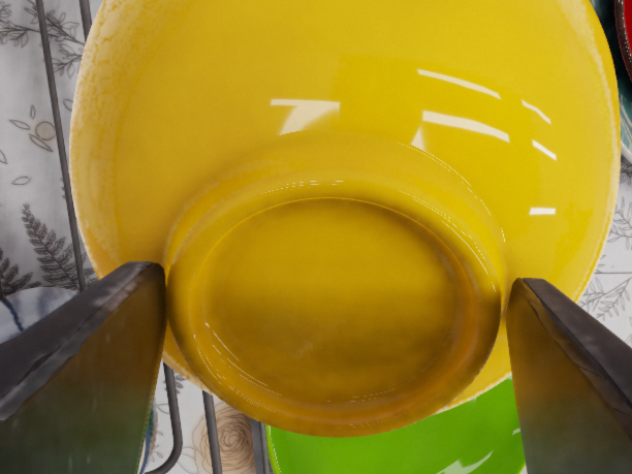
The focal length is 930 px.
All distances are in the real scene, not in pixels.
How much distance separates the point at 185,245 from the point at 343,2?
0.043m

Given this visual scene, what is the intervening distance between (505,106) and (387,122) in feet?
0.062

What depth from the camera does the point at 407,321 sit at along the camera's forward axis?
148 mm

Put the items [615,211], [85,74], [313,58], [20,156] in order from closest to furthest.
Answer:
[313,58] → [85,74] → [20,156] → [615,211]

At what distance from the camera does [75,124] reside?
0.165 metres

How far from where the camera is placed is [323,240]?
0.461 ft

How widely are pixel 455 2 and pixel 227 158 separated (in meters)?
0.042

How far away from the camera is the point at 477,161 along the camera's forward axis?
0.140 meters

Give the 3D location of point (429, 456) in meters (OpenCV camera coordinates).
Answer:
(0.055, 0.106, 0.446)

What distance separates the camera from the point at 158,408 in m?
0.403

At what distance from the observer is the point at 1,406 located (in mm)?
88

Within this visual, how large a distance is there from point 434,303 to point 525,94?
0.116 ft

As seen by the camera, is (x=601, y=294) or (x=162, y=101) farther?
(x=601, y=294)

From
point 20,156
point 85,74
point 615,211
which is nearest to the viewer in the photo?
point 85,74

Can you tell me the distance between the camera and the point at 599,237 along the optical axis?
16.1 centimetres

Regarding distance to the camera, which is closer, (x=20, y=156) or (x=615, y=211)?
(x=20, y=156)

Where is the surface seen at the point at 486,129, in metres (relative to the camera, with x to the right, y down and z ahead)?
(0.026, -0.016, 0.139)

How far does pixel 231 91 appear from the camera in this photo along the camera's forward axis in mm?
139

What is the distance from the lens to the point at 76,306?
0.120 meters

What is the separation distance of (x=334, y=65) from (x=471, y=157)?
25mm

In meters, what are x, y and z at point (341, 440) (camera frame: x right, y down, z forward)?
(0.012, 0.093, 0.424)

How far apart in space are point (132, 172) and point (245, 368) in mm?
37

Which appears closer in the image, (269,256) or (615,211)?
(269,256)
